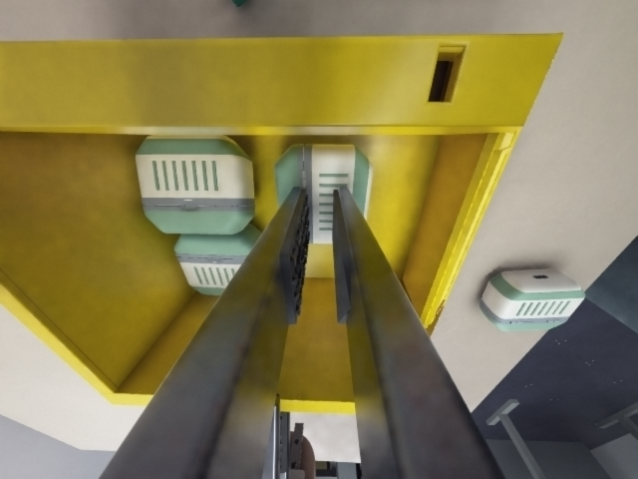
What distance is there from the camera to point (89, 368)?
0.072 metres

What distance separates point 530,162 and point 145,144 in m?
0.184

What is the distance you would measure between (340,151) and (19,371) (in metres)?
0.475

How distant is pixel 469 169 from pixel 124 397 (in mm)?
165

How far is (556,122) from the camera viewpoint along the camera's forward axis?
0.305ft

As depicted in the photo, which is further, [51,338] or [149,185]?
[149,185]

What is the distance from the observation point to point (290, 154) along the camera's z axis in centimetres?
8.0

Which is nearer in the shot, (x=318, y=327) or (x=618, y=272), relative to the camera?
(x=318, y=327)

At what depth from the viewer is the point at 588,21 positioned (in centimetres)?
7.6

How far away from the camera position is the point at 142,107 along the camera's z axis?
31mm

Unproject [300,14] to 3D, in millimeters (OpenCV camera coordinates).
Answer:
(-7, -89, 77)

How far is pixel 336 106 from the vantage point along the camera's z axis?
3.0cm

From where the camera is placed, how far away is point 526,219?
0.119 m

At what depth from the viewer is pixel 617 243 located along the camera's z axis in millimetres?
126

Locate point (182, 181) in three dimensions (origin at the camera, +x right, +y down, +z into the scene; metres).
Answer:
(-0.058, -0.025, 0.084)

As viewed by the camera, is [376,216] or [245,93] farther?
[376,216]

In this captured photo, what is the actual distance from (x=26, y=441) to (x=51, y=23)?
0.701 meters
